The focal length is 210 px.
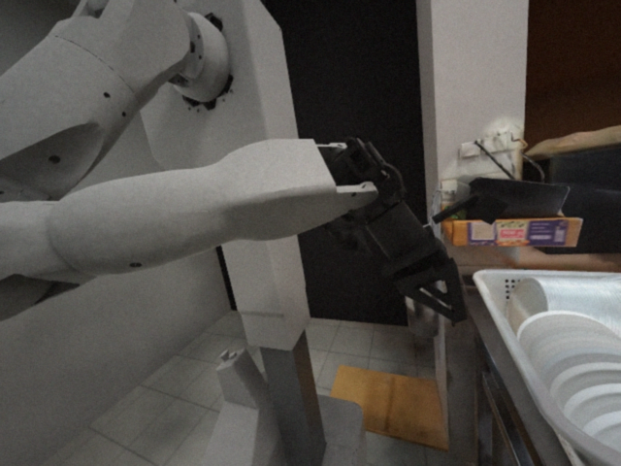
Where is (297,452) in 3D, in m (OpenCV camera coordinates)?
(-0.046, 0.769, 0.749)

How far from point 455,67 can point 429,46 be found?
13.0 centimetres

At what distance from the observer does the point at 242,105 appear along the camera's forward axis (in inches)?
18.86

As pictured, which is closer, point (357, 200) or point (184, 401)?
point (357, 200)

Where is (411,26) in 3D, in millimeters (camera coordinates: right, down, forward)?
(621, -1263, 1311)

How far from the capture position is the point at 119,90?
1.023ft

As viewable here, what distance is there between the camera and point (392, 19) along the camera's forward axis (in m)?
1.338

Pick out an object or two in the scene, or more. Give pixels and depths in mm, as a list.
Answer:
- white plastic basket [594, 450]: 200 mm

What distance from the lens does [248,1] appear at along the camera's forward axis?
442 millimetres

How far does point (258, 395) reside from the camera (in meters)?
0.818

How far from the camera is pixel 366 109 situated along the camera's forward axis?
1.509m

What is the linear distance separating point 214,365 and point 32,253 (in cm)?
189.1

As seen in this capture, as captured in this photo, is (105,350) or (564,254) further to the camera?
(105,350)

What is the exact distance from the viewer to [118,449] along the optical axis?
3.928 feet

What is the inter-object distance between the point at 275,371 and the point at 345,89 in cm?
172.8

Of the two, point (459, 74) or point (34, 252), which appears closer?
point (34, 252)

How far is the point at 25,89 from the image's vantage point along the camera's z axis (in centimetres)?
24.8

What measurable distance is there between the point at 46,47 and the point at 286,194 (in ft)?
1.205
